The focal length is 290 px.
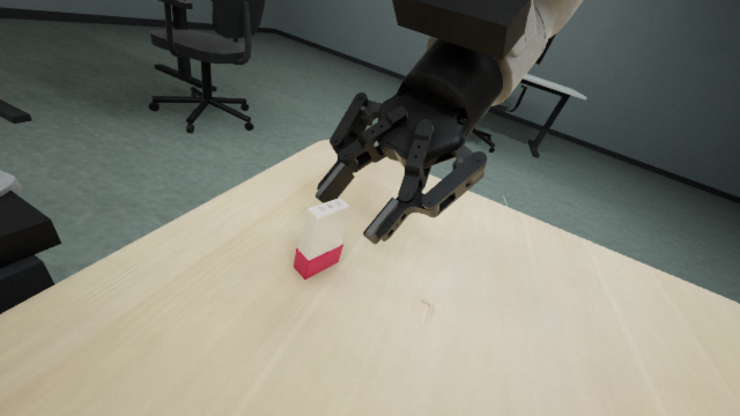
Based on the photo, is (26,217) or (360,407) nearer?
(360,407)

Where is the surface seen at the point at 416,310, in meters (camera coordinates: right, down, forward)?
(0.040, 0.088, 0.250)

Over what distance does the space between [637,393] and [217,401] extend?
0.318 meters

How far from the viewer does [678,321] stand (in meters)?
0.334

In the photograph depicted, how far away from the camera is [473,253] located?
1.105ft

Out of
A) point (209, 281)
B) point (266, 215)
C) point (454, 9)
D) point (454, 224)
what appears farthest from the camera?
point (454, 224)

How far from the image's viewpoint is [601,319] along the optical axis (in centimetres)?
30.3

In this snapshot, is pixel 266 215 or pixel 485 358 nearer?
pixel 485 358

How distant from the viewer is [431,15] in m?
0.201

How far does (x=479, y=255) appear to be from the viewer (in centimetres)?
33.6

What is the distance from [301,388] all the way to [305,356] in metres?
0.020

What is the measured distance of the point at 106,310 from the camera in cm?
18.6

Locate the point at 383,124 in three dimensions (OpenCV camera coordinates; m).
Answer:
(0.011, -0.071, 0.247)

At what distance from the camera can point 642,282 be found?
0.383 metres

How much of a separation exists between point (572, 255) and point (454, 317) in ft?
0.795

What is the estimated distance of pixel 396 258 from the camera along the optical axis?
0.296 meters

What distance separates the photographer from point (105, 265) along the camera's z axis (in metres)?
0.210

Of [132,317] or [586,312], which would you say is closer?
[132,317]

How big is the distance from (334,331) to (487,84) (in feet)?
0.728

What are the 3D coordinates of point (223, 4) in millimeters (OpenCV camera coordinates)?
(-753, -1050, 1501)

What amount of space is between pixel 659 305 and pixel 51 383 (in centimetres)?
55.1

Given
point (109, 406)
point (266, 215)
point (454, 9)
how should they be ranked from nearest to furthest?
1. point (109, 406)
2. point (454, 9)
3. point (266, 215)

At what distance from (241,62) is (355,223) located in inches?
75.24
